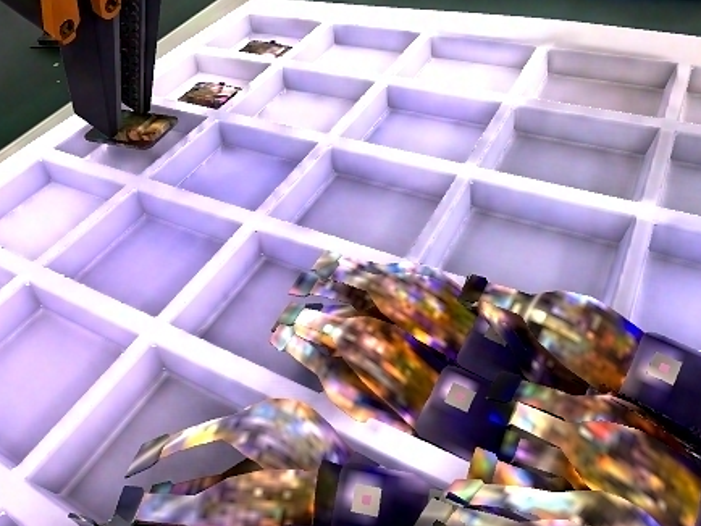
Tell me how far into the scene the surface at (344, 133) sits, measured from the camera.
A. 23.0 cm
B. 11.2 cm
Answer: A
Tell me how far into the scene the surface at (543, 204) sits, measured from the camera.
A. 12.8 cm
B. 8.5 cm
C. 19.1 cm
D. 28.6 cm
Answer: C
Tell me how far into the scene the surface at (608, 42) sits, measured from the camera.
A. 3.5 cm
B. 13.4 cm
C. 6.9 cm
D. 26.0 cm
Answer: D
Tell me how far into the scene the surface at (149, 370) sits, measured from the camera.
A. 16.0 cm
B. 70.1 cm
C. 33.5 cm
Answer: A
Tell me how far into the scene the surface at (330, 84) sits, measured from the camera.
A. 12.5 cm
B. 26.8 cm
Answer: B
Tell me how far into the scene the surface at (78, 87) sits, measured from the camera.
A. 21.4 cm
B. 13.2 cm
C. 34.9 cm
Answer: A
